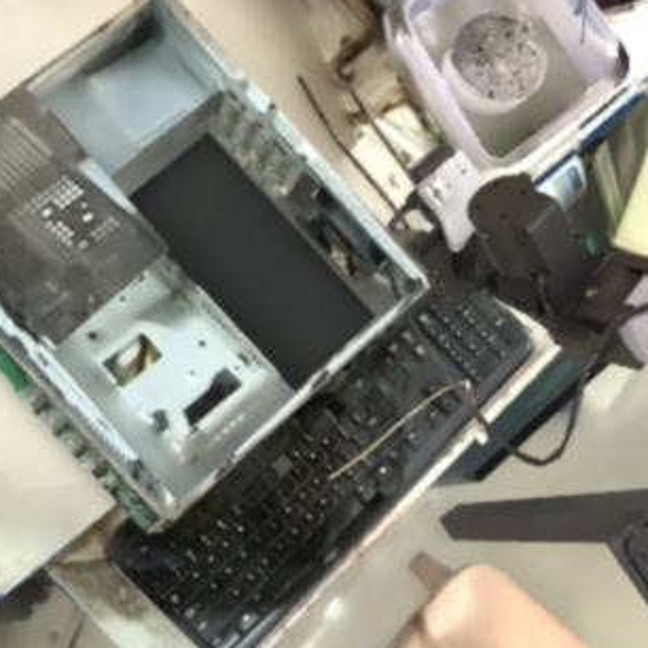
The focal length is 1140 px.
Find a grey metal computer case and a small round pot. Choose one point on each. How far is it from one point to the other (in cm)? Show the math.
Grey metal computer case: at (227, 308), depth ≈ 101.8 cm
Small round pot: at (464, 90), depth ≈ 108.5 cm
Gap in the image plane ≈ 30.0 cm
Depth gap = 108.5 − 101.8 = 6.7 cm
Total distance = √(gap in the image plane² + depth gap²) = √(30.0² + 6.7²) = 30.7 cm
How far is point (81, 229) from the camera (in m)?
0.860
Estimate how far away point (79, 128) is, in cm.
90.4
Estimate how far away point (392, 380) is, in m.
1.131
